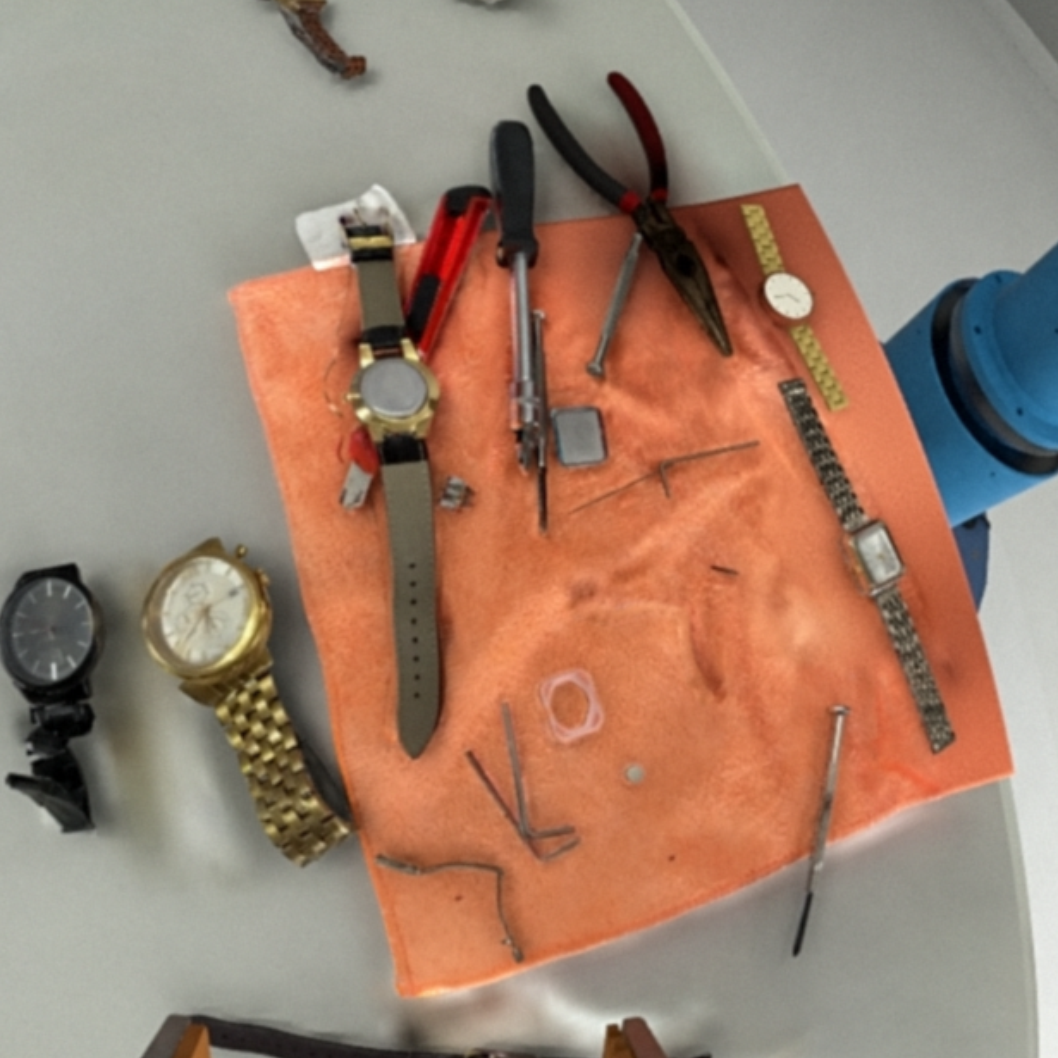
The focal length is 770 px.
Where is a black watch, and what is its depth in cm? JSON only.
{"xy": [66, 611], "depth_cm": 26.0}
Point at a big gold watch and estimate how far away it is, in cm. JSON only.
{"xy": [200, 628], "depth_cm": 25.4}
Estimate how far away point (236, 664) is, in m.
0.248
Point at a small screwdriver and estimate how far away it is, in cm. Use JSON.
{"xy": [824, 812], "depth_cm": 24.8}
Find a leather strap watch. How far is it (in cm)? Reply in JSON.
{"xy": [387, 386], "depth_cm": 27.6}
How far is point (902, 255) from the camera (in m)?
1.215
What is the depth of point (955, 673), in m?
0.267
